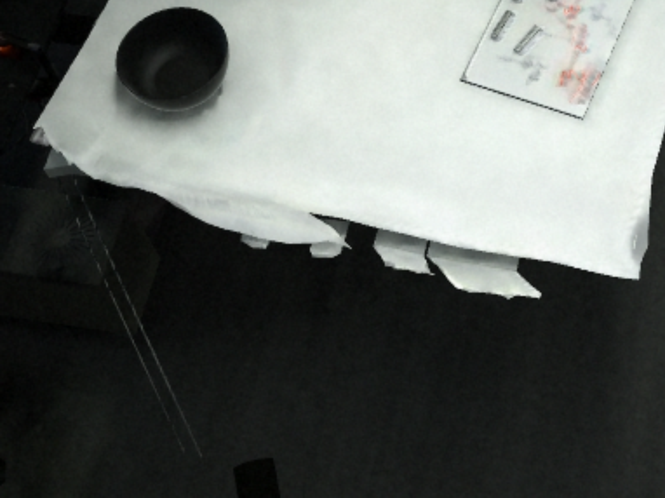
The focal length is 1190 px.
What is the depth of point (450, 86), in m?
1.795
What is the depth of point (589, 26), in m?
1.828
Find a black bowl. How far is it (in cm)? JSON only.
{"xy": [176, 79], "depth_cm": 182.1}
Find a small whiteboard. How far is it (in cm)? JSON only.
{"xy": [592, 23], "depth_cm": 183.0}
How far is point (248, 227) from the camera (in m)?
1.686
